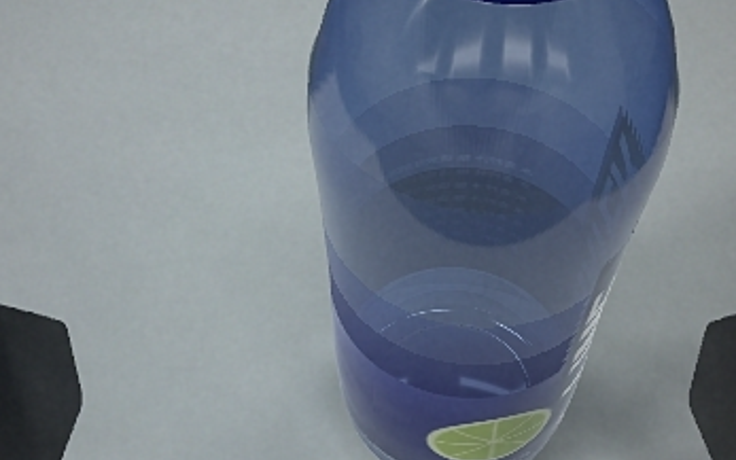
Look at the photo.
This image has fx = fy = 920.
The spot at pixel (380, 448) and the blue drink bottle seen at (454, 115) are 15 centimetres apart.
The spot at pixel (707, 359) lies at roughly 10 centimetres from the camera.
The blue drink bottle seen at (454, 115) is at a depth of 15 centimetres.
